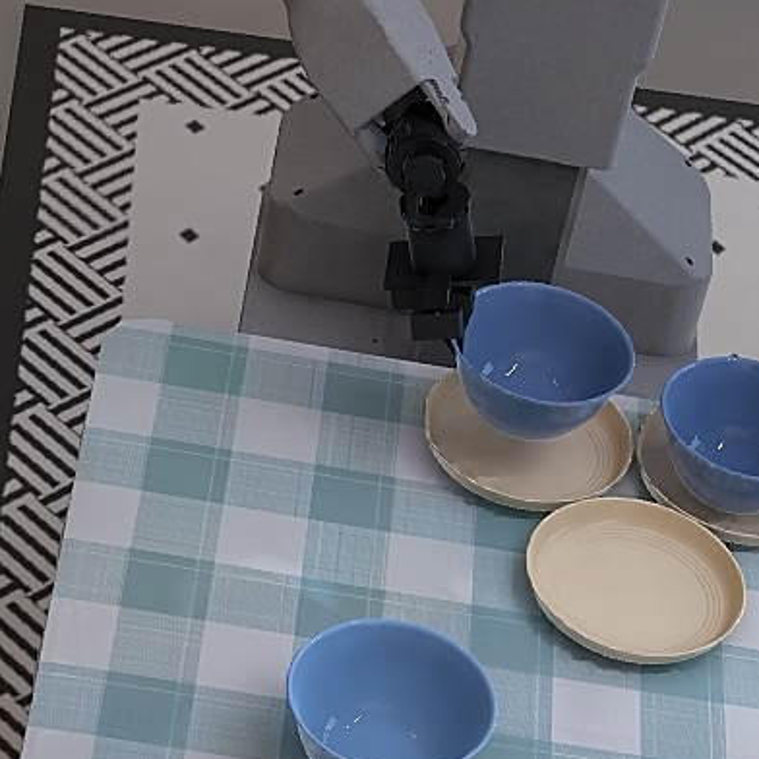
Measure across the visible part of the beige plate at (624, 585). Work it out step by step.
Physical size ≈ 19.6 cm
Edges: (534, 531), (731, 629)
Apparent size = √((731 − 534)² + (629 − 531)²) = 220 px
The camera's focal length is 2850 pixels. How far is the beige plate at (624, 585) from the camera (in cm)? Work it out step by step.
Distance from the camera = focal length × physical size ÷ apparent size = 2850 × 19.6 ÷ 220 = 253.9 cm
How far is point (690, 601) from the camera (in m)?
2.543
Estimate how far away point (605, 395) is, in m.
2.523
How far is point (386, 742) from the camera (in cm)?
234.5
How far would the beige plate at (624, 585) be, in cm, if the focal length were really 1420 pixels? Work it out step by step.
Distance from the camera = focal length × physical size ÷ apparent size = 1420 × 19.6 ÷ 220 = 126.5 cm
